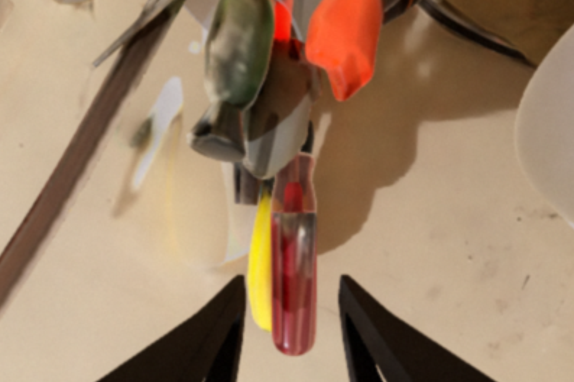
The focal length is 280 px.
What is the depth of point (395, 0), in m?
0.100
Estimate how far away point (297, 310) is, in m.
0.115
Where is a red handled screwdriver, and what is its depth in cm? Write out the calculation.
Position in the image: (301, 285)
Edges: (293, 158), (293, 355)
Span in pixels = 355 - 158 = 197 px
Actual span ≈ 8.1 cm
Distance = focal length × actual span / span in pixels = 280 × 8.1 / 197 = 11.5 cm
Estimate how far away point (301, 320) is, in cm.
11.6
